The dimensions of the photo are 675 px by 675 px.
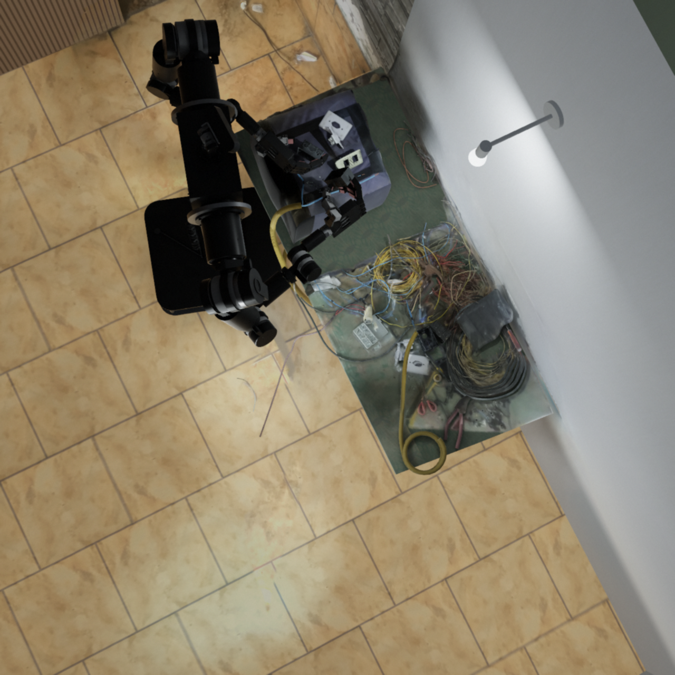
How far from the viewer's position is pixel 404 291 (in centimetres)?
406.7

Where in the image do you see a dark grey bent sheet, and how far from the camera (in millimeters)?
[490,312], 4009 millimeters

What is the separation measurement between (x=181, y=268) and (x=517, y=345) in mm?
1587

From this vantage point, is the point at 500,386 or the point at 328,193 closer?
the point at 328,193

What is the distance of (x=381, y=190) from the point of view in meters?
3.799

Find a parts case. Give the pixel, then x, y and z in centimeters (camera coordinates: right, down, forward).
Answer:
[364,336], at (11.9, -0.6, 402.9)

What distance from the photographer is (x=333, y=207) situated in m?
3.420

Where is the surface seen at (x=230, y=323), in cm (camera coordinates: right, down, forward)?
(-37.7, -4.9, 323.3)

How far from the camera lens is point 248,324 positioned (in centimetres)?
328.8

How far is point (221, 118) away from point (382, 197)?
1.204m

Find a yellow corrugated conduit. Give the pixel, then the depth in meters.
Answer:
[272,234], 3.790 meters

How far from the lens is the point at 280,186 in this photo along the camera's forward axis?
3.741 metres

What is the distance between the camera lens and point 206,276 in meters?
4.316

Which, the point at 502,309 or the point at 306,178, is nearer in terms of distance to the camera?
the point at 306,178

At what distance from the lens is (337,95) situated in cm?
380.7

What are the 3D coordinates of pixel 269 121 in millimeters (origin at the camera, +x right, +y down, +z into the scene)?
(-278, -884, 3767)

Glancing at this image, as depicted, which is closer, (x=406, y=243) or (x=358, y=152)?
(x=358, y=152)

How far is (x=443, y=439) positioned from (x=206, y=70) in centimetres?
184.3

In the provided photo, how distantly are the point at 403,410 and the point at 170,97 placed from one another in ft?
5.241

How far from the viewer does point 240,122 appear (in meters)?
3.483
